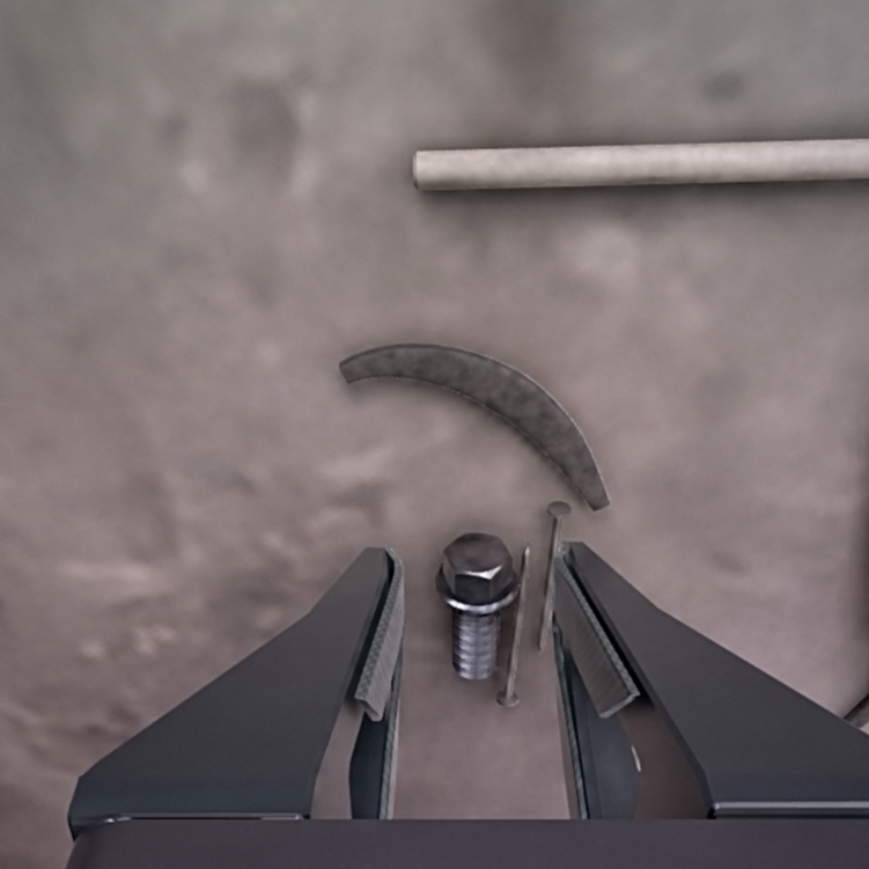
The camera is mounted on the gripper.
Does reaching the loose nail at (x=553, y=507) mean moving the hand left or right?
right
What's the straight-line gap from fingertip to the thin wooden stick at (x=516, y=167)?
6.4 cm
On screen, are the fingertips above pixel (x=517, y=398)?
no
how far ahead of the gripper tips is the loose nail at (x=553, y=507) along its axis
1.4 cm
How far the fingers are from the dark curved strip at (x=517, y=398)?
3.1 cm
